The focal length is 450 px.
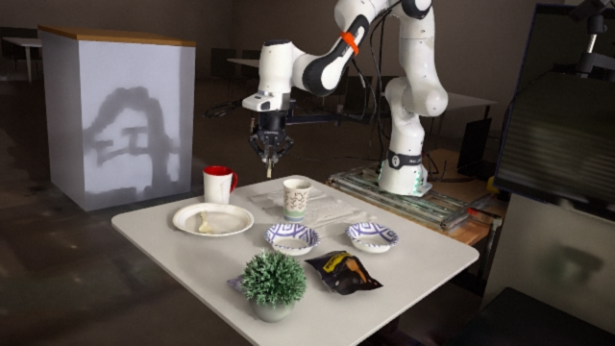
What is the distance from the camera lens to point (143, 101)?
292.3 centimetres

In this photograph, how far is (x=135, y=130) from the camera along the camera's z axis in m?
2.944

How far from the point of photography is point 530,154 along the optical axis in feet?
4.905

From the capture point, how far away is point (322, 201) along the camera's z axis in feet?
4.942

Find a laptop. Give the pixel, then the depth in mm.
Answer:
(469,148), 2114 mm

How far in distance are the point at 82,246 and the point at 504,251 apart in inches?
84.41

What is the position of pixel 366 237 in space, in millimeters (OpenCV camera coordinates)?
(171, 187, 1285)

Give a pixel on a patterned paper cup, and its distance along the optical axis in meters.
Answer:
(299, 197), 1.280 meters

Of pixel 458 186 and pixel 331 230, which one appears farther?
pixel 458 186

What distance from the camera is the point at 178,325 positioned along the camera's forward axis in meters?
1.942

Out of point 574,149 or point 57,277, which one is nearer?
point 574,149

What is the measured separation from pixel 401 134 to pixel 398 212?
272 millimetres

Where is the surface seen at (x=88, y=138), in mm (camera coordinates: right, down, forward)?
(-1346, -210, 2742)

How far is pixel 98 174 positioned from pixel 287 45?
2167 millimetres

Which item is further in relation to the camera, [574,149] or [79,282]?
[79,282]

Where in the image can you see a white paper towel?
[330, 228]

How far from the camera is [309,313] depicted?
0.921 metres

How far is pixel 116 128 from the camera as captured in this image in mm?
2847

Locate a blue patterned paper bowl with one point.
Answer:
[289, 238]

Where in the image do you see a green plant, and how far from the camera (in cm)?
(263,281), 84.5 cm

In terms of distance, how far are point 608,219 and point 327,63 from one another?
100.2 cm

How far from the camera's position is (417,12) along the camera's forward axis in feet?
4.190

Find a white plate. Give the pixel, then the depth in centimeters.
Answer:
[189, 220], 126.2 centimeters
